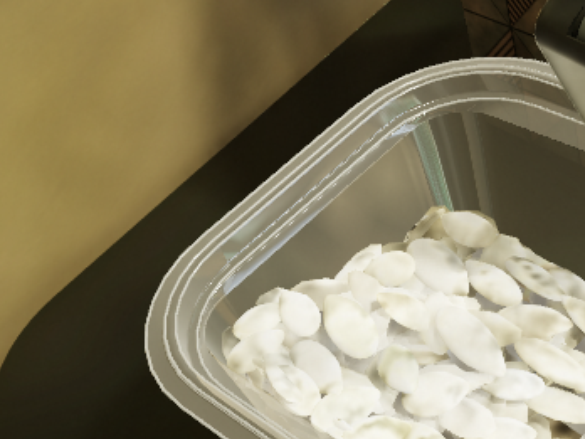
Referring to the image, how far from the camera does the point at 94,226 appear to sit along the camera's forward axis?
58.3cm

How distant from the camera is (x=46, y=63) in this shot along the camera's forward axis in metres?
0.532

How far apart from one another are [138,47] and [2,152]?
78mm

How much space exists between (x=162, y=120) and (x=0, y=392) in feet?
0.470

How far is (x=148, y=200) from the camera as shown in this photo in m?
0.602

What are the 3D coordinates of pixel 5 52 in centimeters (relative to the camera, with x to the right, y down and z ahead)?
(-11.4, -6.6, 51.6)

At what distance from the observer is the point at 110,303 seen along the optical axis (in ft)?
1.831

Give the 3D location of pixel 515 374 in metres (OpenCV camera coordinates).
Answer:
(0.054, 0.038, 0.314)

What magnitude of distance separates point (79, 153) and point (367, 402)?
28.8 cm

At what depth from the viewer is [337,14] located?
654 millimetres

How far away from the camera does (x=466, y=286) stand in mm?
338

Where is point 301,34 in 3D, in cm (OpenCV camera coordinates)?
(0.5, -9.2, 64.0)

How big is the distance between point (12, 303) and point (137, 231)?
0.212 ft

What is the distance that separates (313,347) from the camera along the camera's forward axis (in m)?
0.321

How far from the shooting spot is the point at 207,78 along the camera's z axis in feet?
1.977

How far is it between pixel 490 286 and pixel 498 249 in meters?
0.018

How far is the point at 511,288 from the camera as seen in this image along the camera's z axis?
0.337m
